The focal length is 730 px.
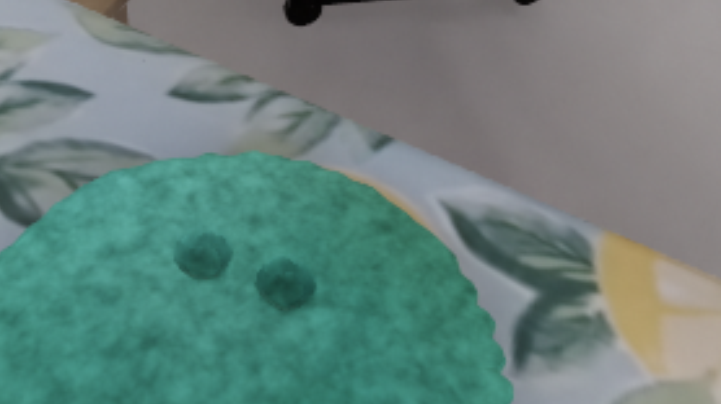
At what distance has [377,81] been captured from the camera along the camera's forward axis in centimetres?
132.4

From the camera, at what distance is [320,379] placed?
5.04 inches

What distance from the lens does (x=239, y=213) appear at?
0.145 m

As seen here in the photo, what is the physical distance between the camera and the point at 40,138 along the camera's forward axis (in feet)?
0.617

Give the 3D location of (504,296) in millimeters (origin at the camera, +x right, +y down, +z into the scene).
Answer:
(35, 23, 187)

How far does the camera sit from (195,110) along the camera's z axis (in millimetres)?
205

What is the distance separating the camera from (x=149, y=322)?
0.421 feet

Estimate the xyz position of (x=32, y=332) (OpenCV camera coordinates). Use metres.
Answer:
(-0.057, 0.022, 0.122)

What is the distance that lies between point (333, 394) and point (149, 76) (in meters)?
0.123

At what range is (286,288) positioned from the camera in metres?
0.141

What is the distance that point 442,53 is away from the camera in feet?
4.607

